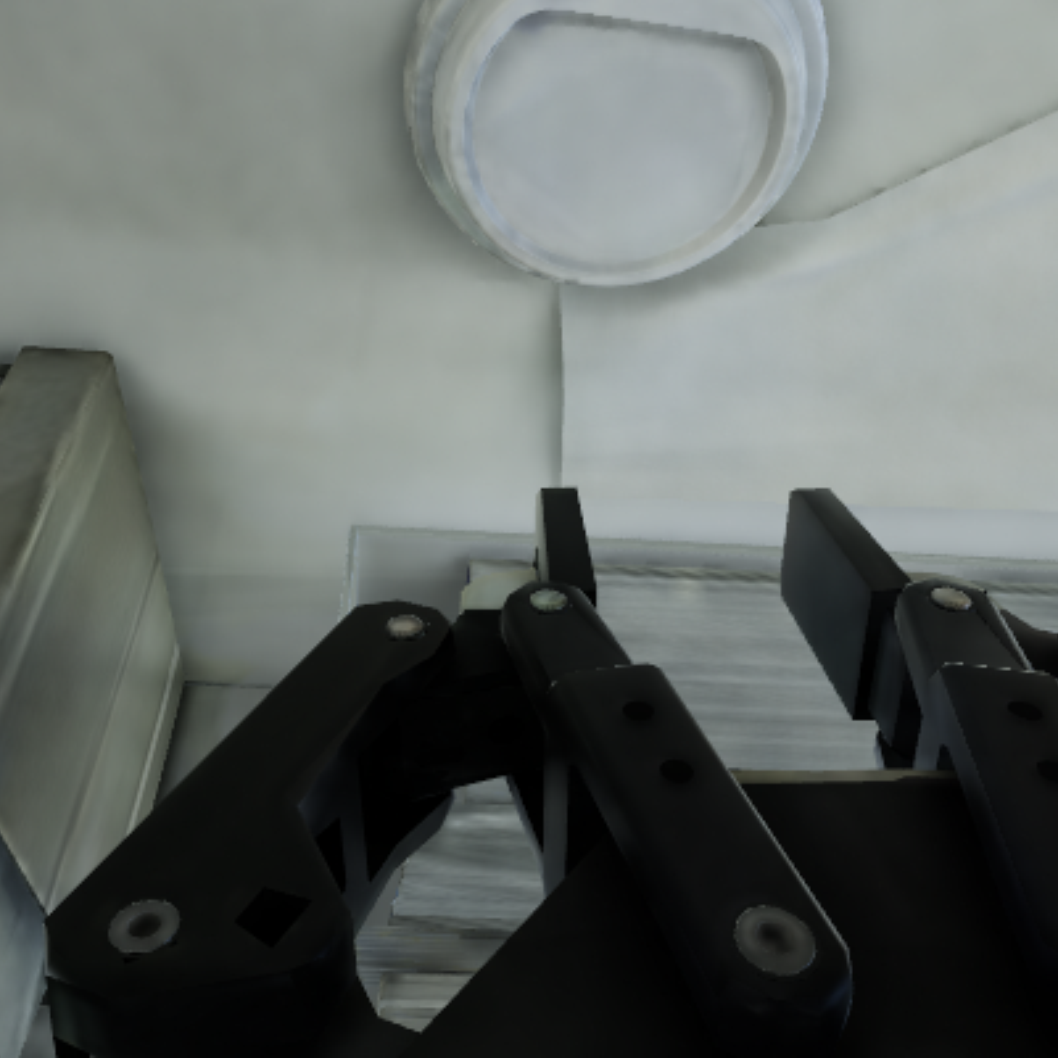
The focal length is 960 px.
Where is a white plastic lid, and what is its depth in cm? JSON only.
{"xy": [584, 14], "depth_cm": 18.7}
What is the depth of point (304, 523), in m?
0.308
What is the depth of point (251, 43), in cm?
20.3
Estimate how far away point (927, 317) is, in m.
0.252
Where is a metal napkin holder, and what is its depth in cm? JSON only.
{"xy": [30, 671], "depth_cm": 21.7}
